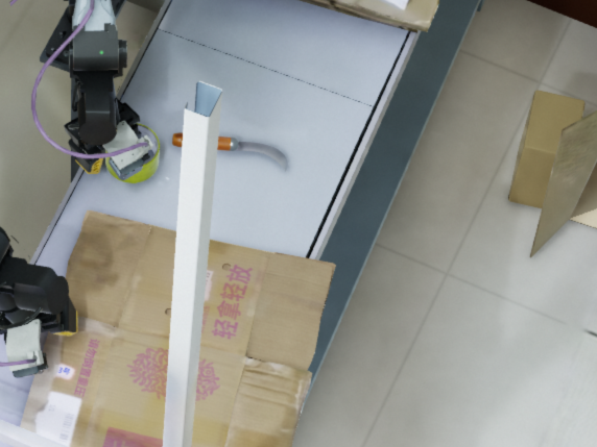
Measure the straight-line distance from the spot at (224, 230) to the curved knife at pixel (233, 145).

around 15cm

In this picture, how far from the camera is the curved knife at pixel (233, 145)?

around 399cm

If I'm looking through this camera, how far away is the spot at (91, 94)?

around 375cm

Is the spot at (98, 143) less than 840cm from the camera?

yes

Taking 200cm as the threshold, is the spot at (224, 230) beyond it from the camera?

yes

